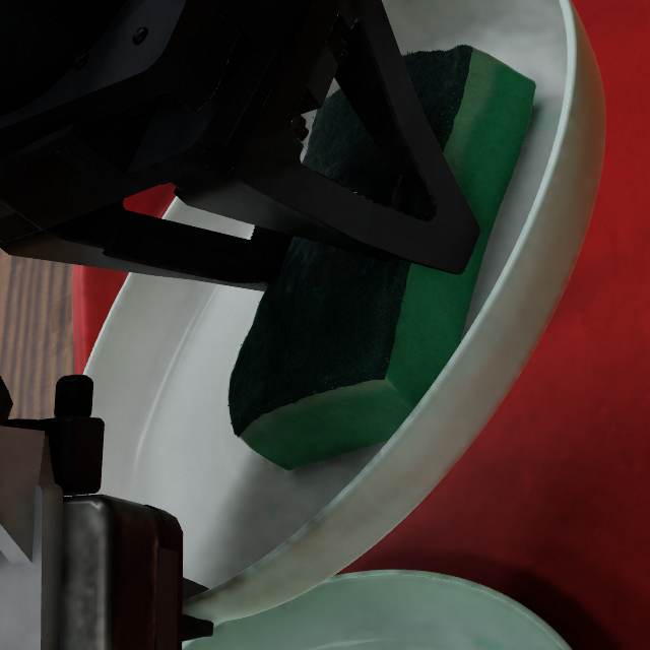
So is pixel column 571, row 306 further from the camera than 30 cm, would you say? Return a boolean.
Answer:
True
Is the camera more than 60 cm away from pixel column 312, row 419? Return a boolean.
Answer:
False
Which is at a greater distance from the camera, pixel column 330, row 601 or pixel column 282, row 275?
Answer:
pixel column 330, row 601
Compare the depth of pixel column 156, row 55 and pixel column 436, row 137. Which is farther?
Answer:
pixel column 436, row 137
Pixel column 138, row 101 — depth? Answer in centimetres. A rough figure will do. Just the number.
Answer:
38
